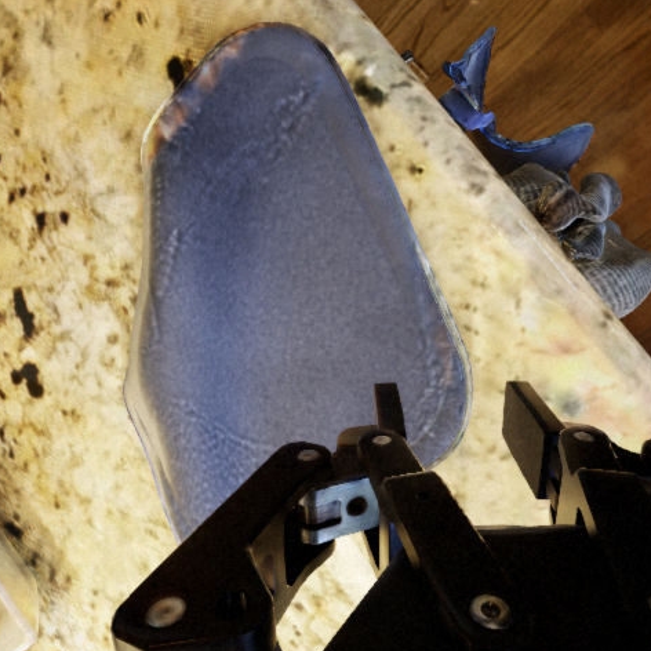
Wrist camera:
depth of the spot at pixel 591,448
I need it in inches.
about 4.4 inches

In this photo, does the spot at pixel 40,40 lie less than 20 inches from the point the shot was taken from? Answer yes or no.
yes

From the camera's point of view, is the spot at pixel 513,283 or the spot at pixel 66,335 farther away?
the spot at pixel 66,335

What depth would a depth sensor at the camera report for the spot at pixel 604,402 in inches?
about 6.8 inches

